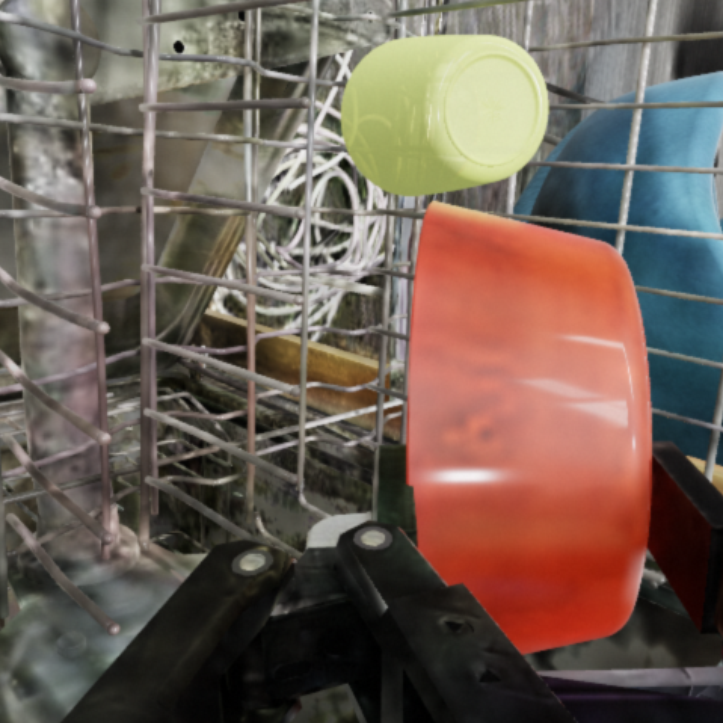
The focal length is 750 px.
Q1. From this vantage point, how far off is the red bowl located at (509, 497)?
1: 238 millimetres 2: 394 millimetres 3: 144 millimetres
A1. 3: 144 millimetres

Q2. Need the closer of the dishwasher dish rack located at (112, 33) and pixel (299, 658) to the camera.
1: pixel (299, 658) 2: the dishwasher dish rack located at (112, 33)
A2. 1: pixel (299, 658)

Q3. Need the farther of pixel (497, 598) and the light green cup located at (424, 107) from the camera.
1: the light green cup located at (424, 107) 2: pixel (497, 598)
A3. 1: the light green cup located at (424, 107)

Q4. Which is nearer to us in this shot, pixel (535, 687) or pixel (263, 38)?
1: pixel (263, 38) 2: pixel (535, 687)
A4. 2: pixel (535, 687)

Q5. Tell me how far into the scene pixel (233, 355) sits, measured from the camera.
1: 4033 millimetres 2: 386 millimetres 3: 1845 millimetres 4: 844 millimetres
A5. 4: 844 millimetres

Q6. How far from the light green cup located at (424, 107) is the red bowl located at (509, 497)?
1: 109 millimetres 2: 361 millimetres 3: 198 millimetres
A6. 3: 198 millimetres

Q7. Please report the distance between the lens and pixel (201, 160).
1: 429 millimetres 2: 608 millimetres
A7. 2: 608 millimetres

